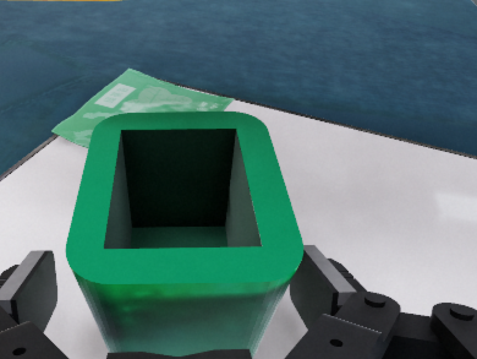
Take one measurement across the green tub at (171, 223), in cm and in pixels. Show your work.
Real size ≈ 6.7 cm
Opposite edges: (70, 229), (301, 236)
Size in the image = √((301 - 70)² + (236 - 229)²) = 231 px
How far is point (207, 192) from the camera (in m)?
0.18
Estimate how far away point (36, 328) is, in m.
0.09
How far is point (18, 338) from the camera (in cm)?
8.3
